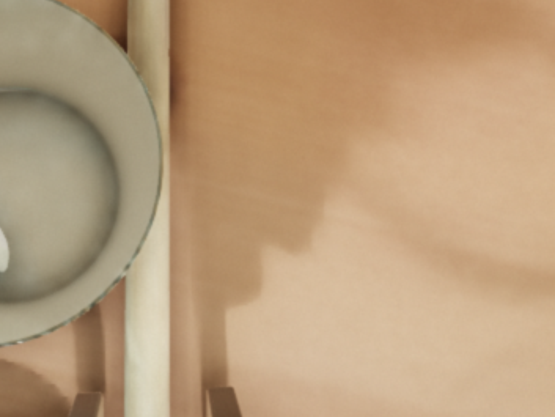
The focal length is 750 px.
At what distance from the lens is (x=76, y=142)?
0.21 metres

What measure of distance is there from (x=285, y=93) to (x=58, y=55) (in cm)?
6.6

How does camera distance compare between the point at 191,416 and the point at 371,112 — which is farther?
the point at 371,112

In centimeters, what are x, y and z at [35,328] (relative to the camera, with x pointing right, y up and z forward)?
(-5.4, -2.7, 16.2)

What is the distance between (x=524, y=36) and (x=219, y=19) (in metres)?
0.09

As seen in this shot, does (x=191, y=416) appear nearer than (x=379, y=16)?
Yes

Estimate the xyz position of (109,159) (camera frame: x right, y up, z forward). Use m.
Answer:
(-0.047, 0.014, 0.206)

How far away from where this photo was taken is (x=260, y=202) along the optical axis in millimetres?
214

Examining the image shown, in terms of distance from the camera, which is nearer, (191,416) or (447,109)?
(191,416)

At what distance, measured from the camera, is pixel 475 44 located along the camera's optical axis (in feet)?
0.76

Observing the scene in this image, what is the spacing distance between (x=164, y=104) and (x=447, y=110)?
82 mm

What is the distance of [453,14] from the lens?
0.23 m

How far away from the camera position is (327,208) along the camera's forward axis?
0.22 metres

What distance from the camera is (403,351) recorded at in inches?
8.42

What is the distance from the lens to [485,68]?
0.23 metres

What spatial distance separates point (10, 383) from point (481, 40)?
0.546ft

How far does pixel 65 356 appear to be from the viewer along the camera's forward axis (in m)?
0.20
